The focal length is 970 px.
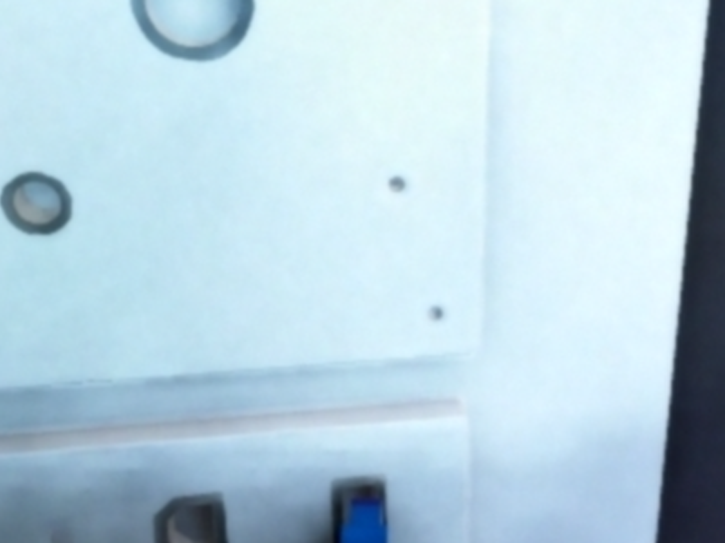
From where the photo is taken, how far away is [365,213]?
19.4 cm

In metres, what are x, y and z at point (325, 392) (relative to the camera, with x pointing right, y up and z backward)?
(-0.008, -0.027, -0.219)

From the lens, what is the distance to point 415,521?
0.225m

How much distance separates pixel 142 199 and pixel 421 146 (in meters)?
0.055

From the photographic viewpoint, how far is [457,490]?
223 mm

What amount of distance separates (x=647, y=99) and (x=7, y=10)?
0.126m

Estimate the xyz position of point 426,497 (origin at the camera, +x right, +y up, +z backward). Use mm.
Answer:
(15, -51, -223)

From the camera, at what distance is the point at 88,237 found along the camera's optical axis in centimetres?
19.0

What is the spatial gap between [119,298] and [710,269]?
13.3cm

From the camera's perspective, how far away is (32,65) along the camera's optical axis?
17.6 cm

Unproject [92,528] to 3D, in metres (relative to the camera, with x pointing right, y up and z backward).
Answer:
(-0.058, -0.055, -0.217)

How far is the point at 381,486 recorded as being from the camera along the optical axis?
0.220 m

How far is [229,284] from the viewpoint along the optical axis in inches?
7.76

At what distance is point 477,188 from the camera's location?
19.4 cm

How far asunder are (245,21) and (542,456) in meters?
0.124

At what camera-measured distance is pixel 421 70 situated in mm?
183
